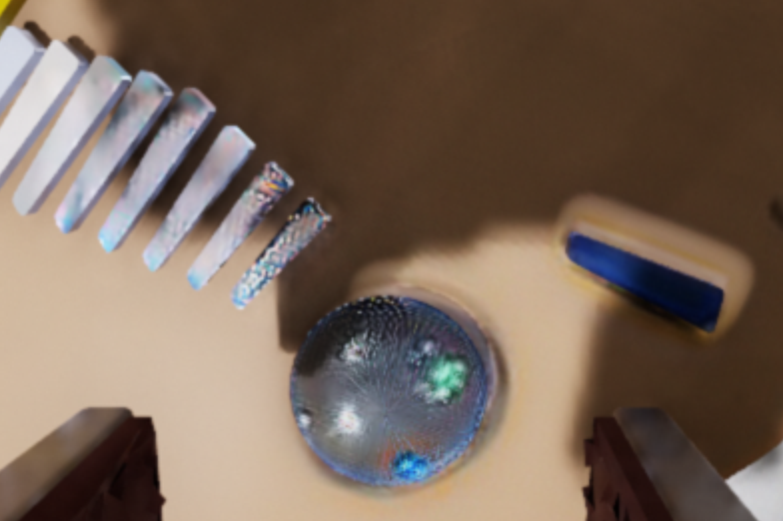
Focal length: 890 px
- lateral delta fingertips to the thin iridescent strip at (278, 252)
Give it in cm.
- Left 1.6 centimetres
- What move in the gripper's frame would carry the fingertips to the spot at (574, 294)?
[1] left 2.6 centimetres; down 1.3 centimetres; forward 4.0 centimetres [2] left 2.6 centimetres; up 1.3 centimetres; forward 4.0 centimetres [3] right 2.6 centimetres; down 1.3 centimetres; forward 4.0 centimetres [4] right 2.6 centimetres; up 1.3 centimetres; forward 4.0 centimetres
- 4
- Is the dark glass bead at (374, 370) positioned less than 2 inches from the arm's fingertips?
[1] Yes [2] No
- 1
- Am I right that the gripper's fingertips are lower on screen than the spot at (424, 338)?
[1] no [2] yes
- 2
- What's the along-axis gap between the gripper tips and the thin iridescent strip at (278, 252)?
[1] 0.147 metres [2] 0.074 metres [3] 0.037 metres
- 3
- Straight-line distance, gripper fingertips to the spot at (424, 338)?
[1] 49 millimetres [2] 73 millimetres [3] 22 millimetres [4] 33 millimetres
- 4
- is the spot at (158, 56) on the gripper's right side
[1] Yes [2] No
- 2
